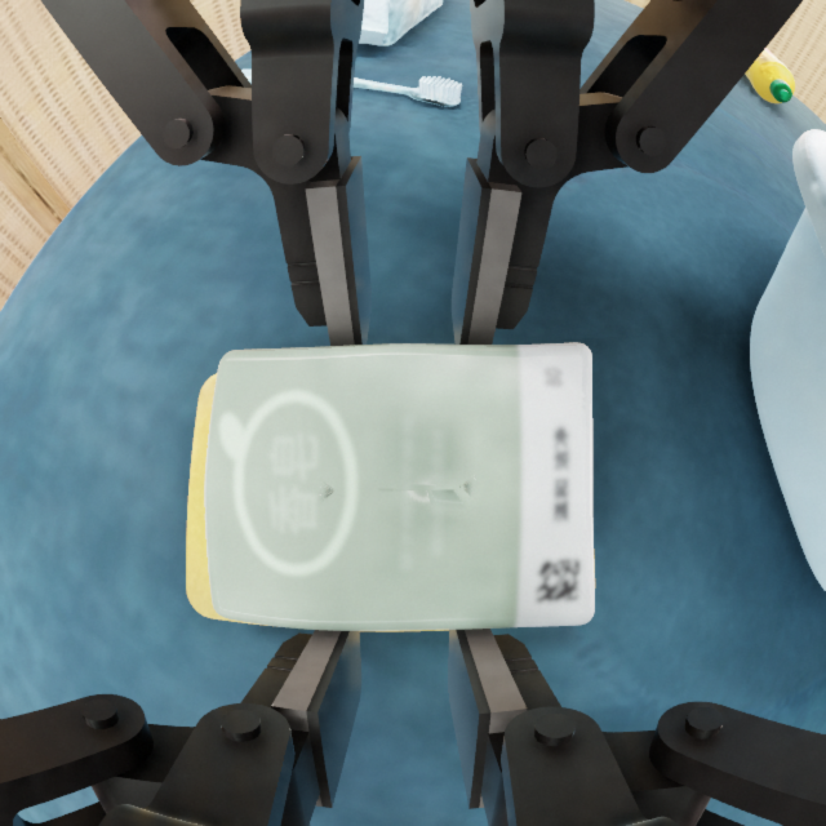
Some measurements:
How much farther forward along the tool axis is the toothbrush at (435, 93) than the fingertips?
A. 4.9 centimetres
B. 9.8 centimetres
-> B
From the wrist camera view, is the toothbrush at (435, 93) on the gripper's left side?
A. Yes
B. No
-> B
